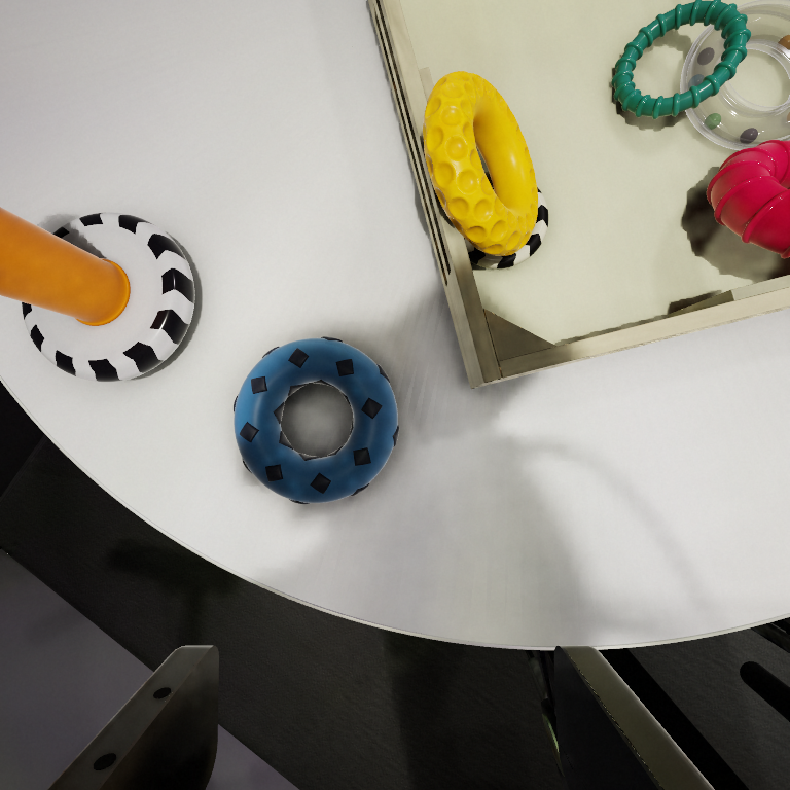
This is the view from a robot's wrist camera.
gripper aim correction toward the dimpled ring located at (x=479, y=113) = Right by 4cm, up by 20cm.
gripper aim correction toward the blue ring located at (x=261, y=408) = Left by 7cm, up by 5cm.
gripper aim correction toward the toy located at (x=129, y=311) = Left by 15cm, up by 11cm.
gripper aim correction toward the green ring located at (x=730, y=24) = Right by 18cm, up by 25cm.
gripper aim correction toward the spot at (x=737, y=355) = Right by 21cm, up by 8cm.
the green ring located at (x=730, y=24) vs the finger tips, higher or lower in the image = Higher.
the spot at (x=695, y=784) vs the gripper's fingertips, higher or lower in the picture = Lower.
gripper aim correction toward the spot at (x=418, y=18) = Right by 2cm, up by 30cm.
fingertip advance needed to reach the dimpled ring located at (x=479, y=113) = 11cm.
